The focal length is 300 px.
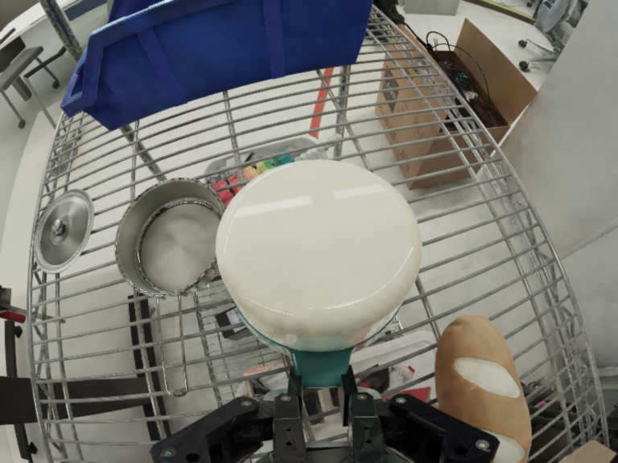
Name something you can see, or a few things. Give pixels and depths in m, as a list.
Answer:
- white pot (330, 235): 0.161 m
- silver steel pot (152, 226): 0.244 m
- silver pot lid (67, 233): 0.240 m

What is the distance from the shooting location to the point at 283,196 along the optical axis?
0.18 meters

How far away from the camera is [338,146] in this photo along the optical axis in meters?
0.83

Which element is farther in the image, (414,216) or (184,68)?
(184,68)

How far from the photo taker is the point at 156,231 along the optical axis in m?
0.24

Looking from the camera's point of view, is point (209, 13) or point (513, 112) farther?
point (513, 112)

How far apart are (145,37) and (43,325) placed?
31.2cm

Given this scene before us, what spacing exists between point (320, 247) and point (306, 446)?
0.10 metres

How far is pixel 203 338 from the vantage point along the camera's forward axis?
758mm

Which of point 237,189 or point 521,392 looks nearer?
point 521,392

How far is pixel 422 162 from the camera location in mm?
930

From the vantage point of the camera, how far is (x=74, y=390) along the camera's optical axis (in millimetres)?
421

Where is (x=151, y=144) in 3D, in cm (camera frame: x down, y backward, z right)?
(-39.9, -120.8, -71.9)

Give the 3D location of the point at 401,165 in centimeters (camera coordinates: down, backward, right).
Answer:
(-25.4, -110.9, 35.7)

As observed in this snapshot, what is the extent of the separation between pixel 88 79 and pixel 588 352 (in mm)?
548

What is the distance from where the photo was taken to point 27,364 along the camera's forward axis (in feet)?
2.60

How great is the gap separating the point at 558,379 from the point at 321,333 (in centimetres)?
23.7

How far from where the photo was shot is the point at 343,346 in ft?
0.53
